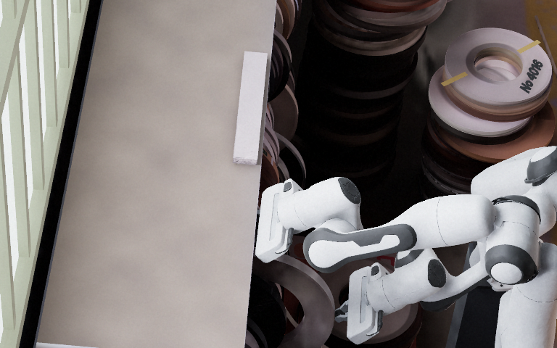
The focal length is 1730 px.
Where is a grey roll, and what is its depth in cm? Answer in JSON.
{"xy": [282, 139], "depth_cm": 509.3}
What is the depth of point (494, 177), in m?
4.282
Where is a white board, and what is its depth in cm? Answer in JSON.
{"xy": [249, 149], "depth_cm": 411.8}
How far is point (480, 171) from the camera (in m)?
5.879
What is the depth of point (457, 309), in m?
4.793
